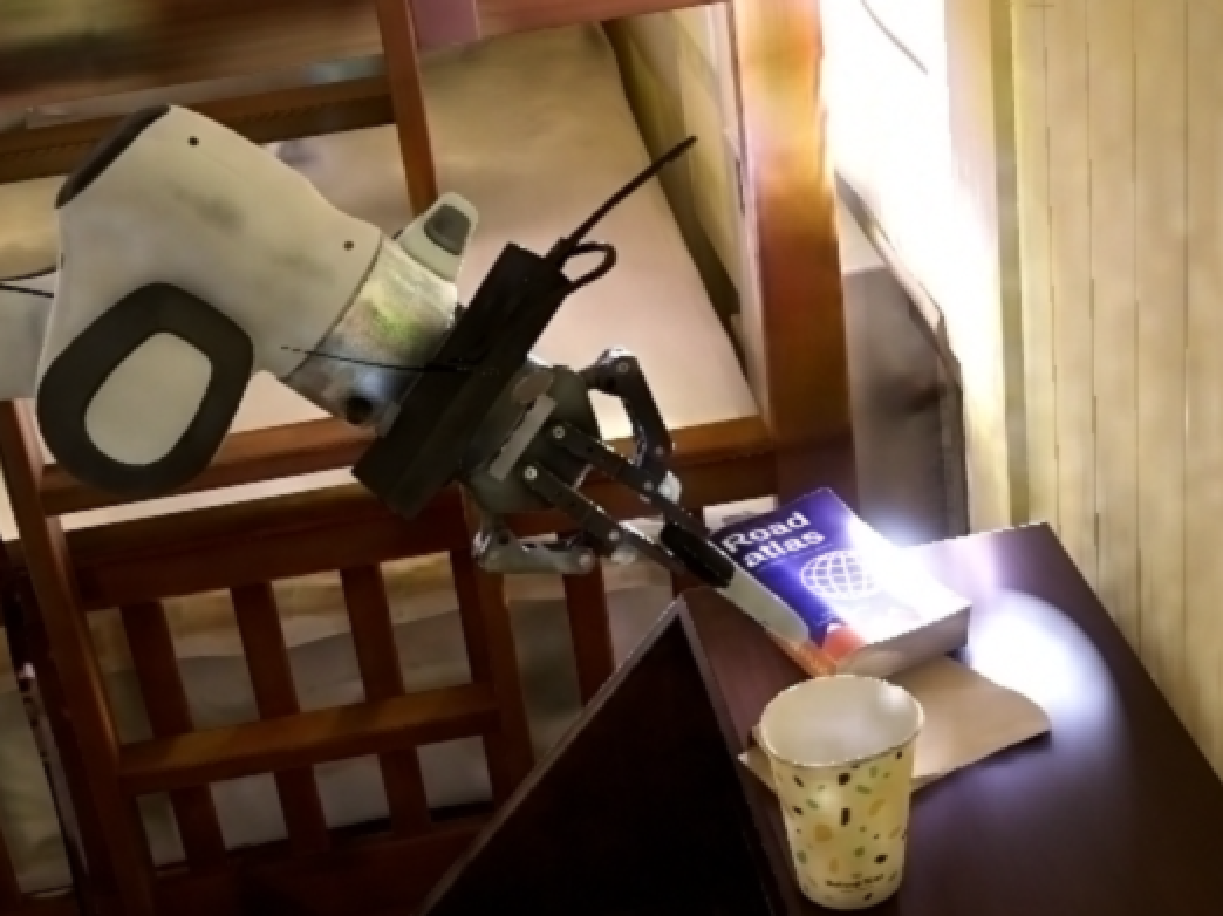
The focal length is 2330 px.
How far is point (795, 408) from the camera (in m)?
2.12
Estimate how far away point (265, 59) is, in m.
1.89
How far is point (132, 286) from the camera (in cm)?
108.3
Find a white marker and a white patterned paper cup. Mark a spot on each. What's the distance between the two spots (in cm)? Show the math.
White marker: at (762, 600), depth ≈ 126.3 cm
White patterned paper cup: at (851, 851), depth ≈ 129.8 cm
Difference in the image plane ≈ 14.9 cm
Depth difference = 129.8 - 126.3 = 3.5 cm
Distance = √(difference in the image plane² + depth difference²) = √(14.9² + 3.5²) = 15.3 cm
